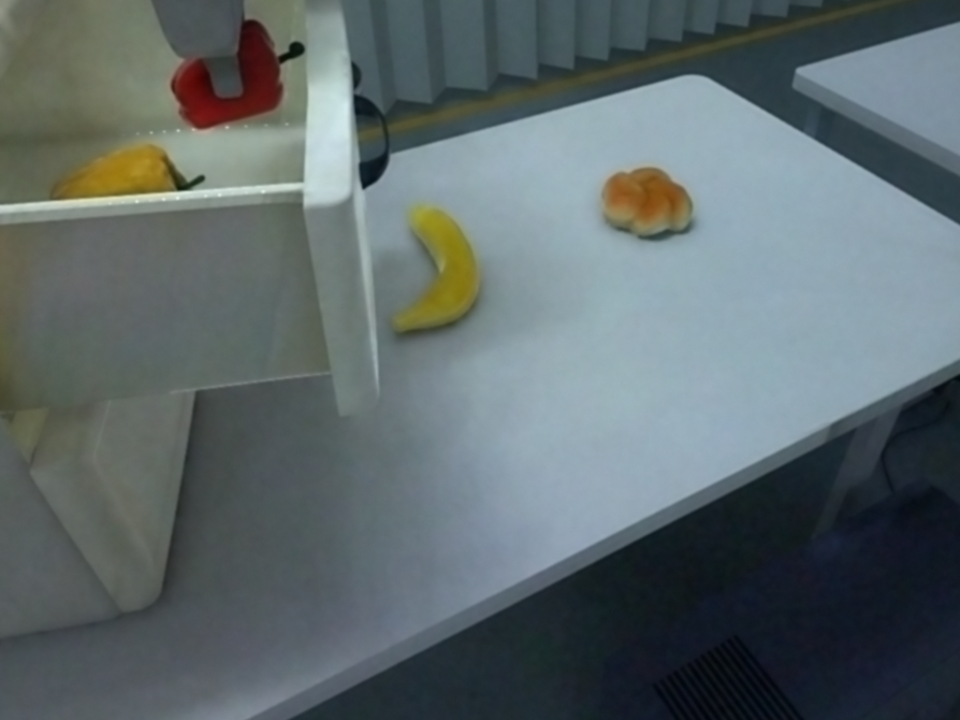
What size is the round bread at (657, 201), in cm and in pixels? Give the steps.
Real size: about 9.5 cm
Endpoints: (603, 201), (691, 201)
Apparent size = 691 - 603 = 88 px
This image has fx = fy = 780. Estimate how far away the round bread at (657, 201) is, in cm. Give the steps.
Distance from the camera = focal length * real size / apparent size = 780 * 9.5 / 88 = 84.2 cm
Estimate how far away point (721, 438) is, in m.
0.636
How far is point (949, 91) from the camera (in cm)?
110.0
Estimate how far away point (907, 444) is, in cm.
158.6
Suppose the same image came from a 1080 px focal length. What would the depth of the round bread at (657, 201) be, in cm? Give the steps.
Distance from the camera = focal length * real size / apparent size = 1080 * 9.5 / 88 = 116.6 cm
